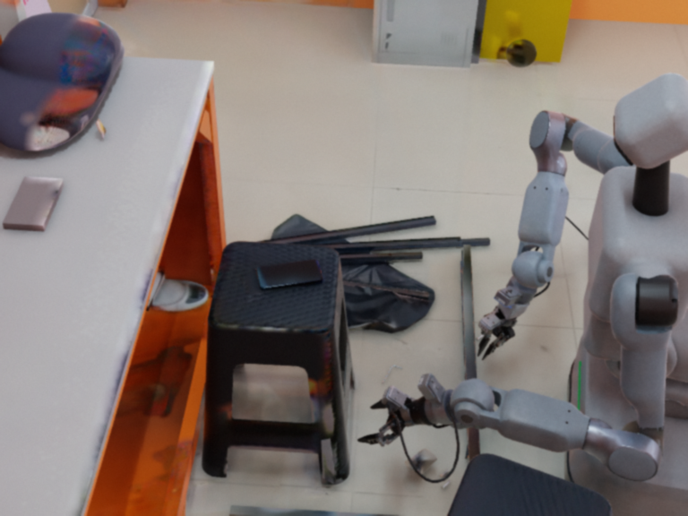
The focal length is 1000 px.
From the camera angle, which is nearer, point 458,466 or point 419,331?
point 458,466

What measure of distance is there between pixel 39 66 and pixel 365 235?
4.378 ft

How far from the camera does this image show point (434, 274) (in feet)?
10.007

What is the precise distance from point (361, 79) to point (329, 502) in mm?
1889

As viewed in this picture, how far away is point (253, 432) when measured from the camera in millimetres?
2388

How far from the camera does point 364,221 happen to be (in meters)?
3.224

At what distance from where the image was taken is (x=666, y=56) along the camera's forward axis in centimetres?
400.6

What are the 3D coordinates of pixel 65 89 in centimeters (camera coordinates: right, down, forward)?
(-57.4, -34.9, 207.5)

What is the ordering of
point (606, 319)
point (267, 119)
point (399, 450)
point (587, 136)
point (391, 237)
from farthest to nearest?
1. point (267, 119)
2. point (391, 237)
3. point (399, 450)
4. point (587, 136)
5. point (606, 319)

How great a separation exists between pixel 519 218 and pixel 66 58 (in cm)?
165.7

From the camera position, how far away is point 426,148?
11.554 ft

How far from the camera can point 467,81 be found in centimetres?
383.9

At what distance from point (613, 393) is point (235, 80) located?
2.037 meters

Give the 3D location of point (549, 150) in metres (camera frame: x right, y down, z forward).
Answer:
(0.516, -0.269, 2.521)

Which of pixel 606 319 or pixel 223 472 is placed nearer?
pixel 606 319

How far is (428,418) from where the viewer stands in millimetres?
2218

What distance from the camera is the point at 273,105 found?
3.696 meters

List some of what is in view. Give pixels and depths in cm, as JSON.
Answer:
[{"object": "black plastic stool", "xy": [236, 308], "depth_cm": 222.8}, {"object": "thin rectangular slab", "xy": [41, 203], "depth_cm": 189.4}, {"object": "black phone", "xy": [296, 270], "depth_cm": 230.6}, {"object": "black plastic bag", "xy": [376, 303], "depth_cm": 283.8}, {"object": "dark backpack", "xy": [49, 81], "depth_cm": 208.6}]
